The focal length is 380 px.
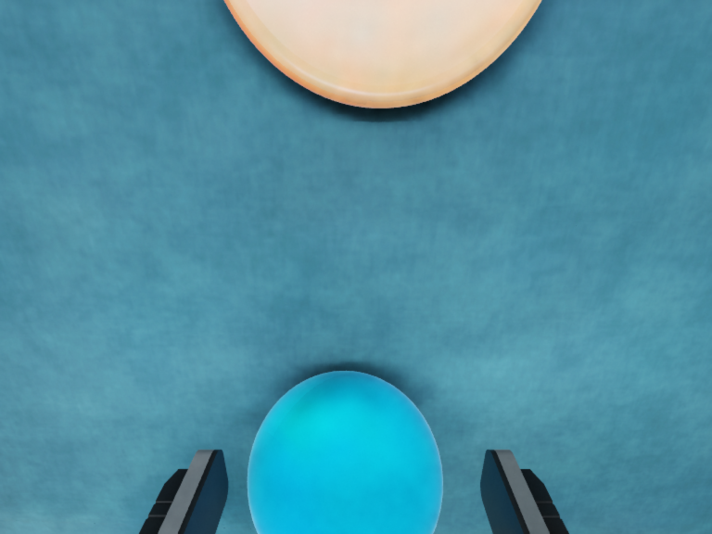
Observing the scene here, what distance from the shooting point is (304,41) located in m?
0.093

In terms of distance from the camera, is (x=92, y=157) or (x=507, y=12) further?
(x=92, y=157)

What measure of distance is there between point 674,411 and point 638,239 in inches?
3.43

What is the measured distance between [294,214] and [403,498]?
89 millimetres

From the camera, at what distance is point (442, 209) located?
0.125 metres

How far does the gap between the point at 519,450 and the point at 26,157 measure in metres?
0.215

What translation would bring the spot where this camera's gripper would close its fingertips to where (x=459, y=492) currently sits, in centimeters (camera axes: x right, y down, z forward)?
(4.9, 4.2, 4.8)

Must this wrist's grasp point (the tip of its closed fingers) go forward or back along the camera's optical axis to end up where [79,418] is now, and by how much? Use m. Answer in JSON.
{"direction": "forward", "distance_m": 0.024}

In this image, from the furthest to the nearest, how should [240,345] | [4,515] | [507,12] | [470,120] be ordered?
[4,515]
[240,345]
[470,120]
[507,12]

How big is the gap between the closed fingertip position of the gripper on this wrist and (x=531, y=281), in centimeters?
8.7

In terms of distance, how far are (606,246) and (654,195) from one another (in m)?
0.021

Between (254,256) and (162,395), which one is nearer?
(254,256)

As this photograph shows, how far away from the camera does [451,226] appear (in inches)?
5.00

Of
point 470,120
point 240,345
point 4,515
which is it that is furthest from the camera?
point 4,515

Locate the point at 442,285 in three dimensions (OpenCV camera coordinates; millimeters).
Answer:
(31, 7, 135)

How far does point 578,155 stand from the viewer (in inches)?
4.69

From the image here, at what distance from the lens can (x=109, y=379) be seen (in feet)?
0.482

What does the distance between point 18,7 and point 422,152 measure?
0.117 meters

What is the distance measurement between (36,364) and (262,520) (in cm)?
10.9

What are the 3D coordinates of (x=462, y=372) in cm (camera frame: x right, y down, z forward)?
(4.3, 4.2, 15.1)

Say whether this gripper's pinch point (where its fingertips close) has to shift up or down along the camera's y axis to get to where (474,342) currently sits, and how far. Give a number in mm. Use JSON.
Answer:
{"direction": "up", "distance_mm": 35}

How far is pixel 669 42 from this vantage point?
4.24 inches

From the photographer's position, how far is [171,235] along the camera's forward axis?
125 mm

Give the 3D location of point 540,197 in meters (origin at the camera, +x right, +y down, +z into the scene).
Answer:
(0.061, -0.023, 0.124)

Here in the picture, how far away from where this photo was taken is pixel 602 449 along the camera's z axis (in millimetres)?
169

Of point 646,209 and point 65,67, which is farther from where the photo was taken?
point 646,209

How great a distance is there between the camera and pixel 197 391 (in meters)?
0.150
